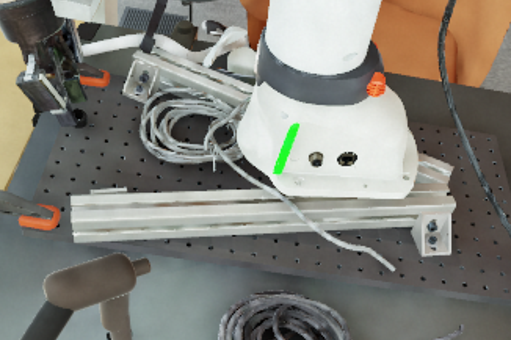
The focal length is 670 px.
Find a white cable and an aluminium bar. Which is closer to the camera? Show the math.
White cable: pixel (137, 39), depth ≈ 93.4 cm
Aluminium bar: pixel (127, 212), depth ≈ 74.7 cm
Compare the depths: 74.7 < 93.4
Closer to the camera: aluminium bar
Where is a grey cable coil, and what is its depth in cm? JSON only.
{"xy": [162, 135], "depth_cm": 88.1}
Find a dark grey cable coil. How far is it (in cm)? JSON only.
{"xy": [317, 318], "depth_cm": 72.8}
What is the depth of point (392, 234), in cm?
83.7
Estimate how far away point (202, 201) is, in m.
0.776
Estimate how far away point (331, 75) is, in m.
0.689
